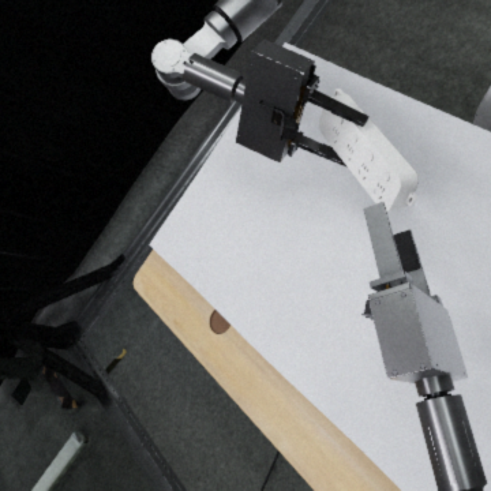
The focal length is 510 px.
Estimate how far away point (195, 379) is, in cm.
172.9
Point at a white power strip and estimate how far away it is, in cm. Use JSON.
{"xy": [393, 173], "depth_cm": 69.2}
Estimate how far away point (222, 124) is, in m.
1.903
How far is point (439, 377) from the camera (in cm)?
51.8
